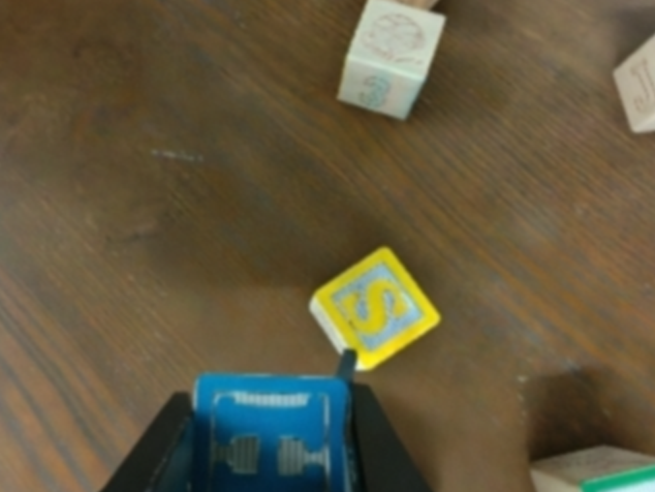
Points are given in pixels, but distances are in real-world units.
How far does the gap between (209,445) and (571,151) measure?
19.2 cm

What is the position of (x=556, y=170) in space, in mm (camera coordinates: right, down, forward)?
(91, -31, 213)

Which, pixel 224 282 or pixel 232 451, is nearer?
pixel 232 451

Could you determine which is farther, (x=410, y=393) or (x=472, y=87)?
(x=472, y=87)

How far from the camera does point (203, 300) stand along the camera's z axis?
7.28 inches

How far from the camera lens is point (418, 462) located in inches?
7.04

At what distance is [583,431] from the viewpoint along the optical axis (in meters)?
0.188

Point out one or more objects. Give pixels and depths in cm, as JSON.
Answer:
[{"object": "wooden block", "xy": [372, 323], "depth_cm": 15.9}]

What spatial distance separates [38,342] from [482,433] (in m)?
0.171

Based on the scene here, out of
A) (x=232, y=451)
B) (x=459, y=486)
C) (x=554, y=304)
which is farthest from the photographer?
(x=554, y=304)

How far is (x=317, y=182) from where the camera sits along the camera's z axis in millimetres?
202

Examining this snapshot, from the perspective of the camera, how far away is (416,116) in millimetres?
213

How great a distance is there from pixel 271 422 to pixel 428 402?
0.357 feet

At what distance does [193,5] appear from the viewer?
0.218 metres

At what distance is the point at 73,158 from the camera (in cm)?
19.4

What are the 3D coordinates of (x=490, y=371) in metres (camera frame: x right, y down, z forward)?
(0.059, 0.046, 0.190)

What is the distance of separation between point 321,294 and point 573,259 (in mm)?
106

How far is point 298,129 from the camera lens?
207 mm
